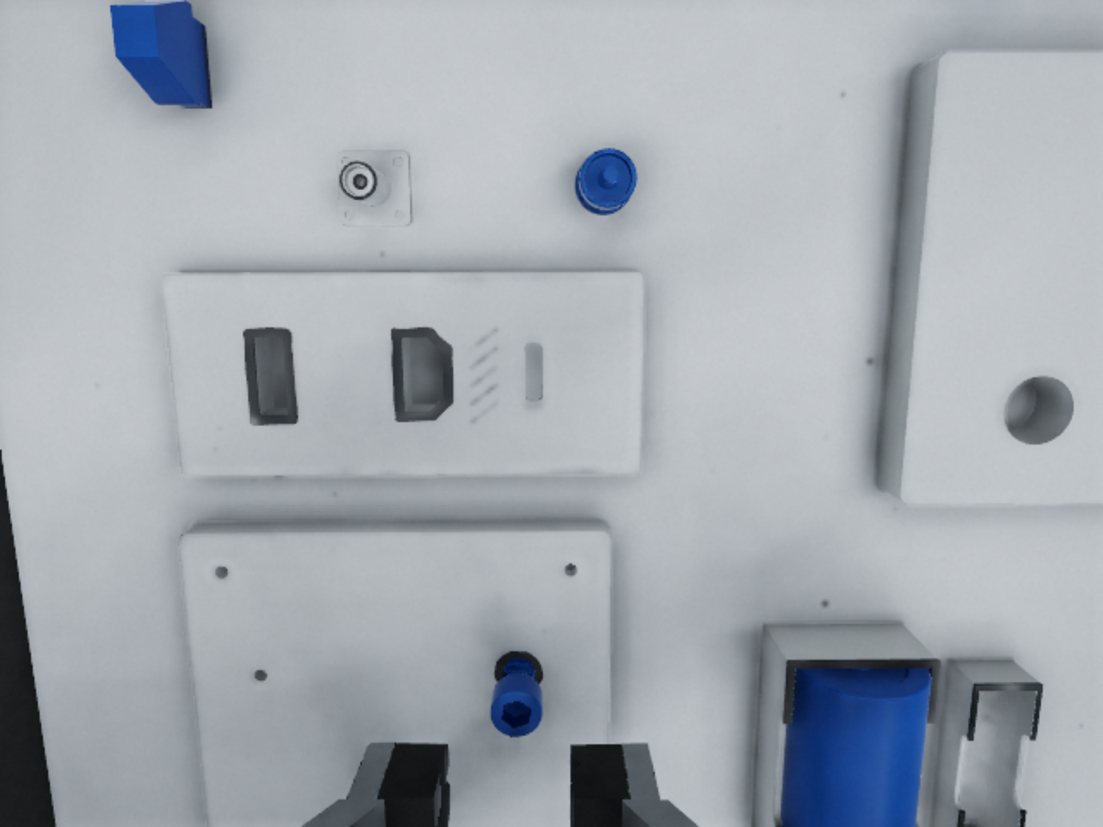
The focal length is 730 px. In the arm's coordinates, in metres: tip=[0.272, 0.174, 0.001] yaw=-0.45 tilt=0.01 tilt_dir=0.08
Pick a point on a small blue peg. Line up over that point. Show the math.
Small blue peg: at (523, 703)
Going straight down, the gripper lands at: (519, 636)
Offset right in the image ≈ 0.001 m
Offset up in the image ≈ -0.011 m
Image right, in the arm's axes = (cos(yaw), sin(yaw)) = (cos(-0.45), sin(-0.45)) = (0.900, -0.435)
Image up, in the arm's axes = (-sin(yaw), cos(yaw)) = (0.435, 0.900)
Move = offset right * image right + offset up * image up = 0.001 * (0.900, -0.435) + (-0.011) * (0.435, 0.900) = (-0.004, -0.010) m
Target = tip + move = (0.272, 0.174) + (-0.004, -0.010) = (0.268, 0.164) m
Length of the move = sqrt((-0.004)^2 + (-0.010)^2) = 0.011 m
Lined up already (within 0.02 m)? 0.011 < 0.02, so yes
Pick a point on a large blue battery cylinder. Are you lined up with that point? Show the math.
Large blue battery cylinder: at (840, 767)
Going straight down, the gripper lands at: (519, 636)
Offset right in the image ≈ 0.078 m
Offset up in the image ≈ -0.023 m
Image right, in the arm's axes = (cos(yaw), sin(yaw)) = (cos(-0.45), sin(-0.45)) = (0.900, -0.435)
Image up, in the arm's axes = (-sin(yaw), cos(yaw)) = (0.435, 0.900)
Move = offset right * image right + offset up * image up = 0.078 * (0.900, -0.435) + (-0.023) * (0.435, 0.900) = (0.060, -0.055) m
Target = tip + move = (0.272, 0.174) + (0.060, -0.055) = (0.332, 0.119) m
Length of the move = sqrt(0.060^2 + (-0.055)^2) = 0.081 m
Lined up (within 0.02 m)? 0.081 >= 0.02, so no
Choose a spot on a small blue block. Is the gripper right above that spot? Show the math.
Small blue block: at (159, 52)
Going straight down, the gripper lands at: (519, 636)
Offset right in the image ≈ -0.071 m
Offset up in the image ≈ 0.139 m
Image right, in the arm's axes = (cos(yaw), sin(yaw)) = (cos(-0.45), sin(-0.45)) = (0.900, -0.435)
Image up, in the arm's axes = (-sin(yaw), cos(yaw)) = (0.435, 0.900)
Move = offset right * image right + offset up * image up = -0.071 * (0.900, -0.435) + 0.139 * (0.435, 0.900) = (-0.003, 0.156) m
Target = tip + move = (0.272, 0.174) + (-0.003, 0.156) = (0.269, 0.330) m
Length of the move = sqrt((-0.003)^2 + 0.156^2) = 0.156 m
Lined up (within 0.02 m)? 0.156 >= 0.02, so no
